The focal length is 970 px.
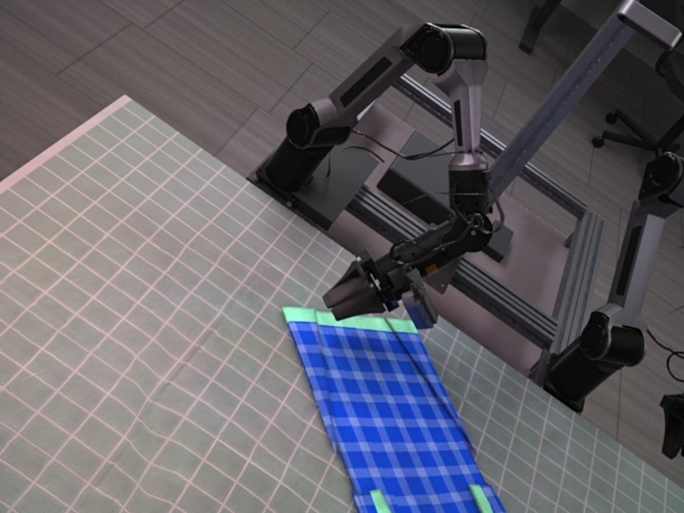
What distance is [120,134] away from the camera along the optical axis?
1.511 metres

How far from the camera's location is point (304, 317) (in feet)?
4.641

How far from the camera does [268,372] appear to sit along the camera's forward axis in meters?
1.314

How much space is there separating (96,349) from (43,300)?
0.093 metres

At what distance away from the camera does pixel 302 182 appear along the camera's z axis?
1596 millimetres

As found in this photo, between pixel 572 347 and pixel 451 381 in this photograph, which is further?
pixel 572 347

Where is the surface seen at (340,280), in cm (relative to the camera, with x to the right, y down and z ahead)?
(-0.1, 3.5, 137.1)

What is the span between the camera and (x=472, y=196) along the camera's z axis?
4.401 ft

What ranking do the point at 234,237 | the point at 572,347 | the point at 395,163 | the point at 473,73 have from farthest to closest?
1. the point at 395,163
2. the point at 572,347
3. the point at 234,237
4. the point at 473,73

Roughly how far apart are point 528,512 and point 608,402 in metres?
1.794

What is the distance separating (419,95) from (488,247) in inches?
15.78

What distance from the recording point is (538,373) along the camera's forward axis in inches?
65.05

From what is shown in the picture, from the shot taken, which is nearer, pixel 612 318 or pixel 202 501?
pixel 202 501

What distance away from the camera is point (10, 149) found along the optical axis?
2493 millimetres

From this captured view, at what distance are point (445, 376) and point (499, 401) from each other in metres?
0.102

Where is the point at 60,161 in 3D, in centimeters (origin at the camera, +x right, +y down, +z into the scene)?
(-40.7, -13.7, 139.7)

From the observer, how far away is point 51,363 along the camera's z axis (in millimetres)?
1144

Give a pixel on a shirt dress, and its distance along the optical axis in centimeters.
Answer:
(363, 404), 135.7 centimeters
